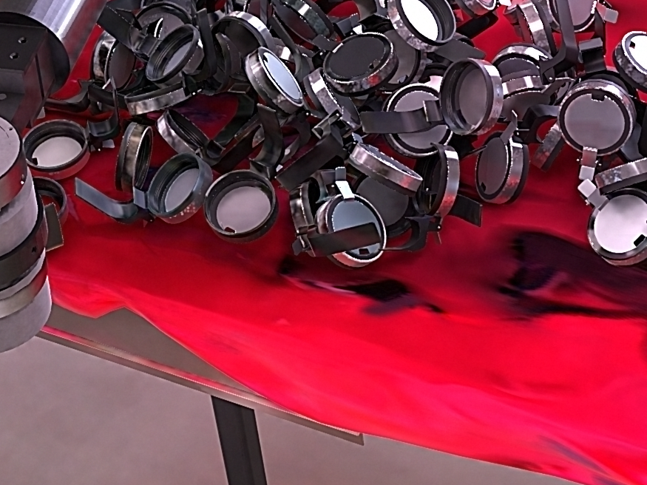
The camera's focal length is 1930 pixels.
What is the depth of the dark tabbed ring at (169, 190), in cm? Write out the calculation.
Physical size ≈ 12.2 cm
Edges: (94, 208), (212, 180)
Size in the image = √((212 - 94)² + (208 - 180)²) = 121 px
Distance from the camera = focal length · physical size / size in the image = 1930 · 12.2 / 121 = 194.6 cm
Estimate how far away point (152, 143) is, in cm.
200.8
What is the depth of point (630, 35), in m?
1.885
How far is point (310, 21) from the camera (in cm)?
199.4
